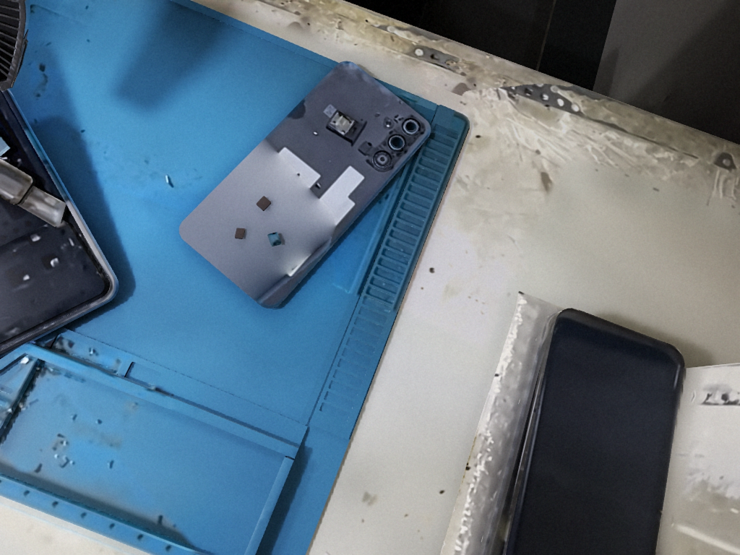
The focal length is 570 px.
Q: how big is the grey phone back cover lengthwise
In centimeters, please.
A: 15.1 centimeters.
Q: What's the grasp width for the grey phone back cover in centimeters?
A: 7.3 centimeters.
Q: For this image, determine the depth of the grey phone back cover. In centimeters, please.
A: 32.9 centimeters.
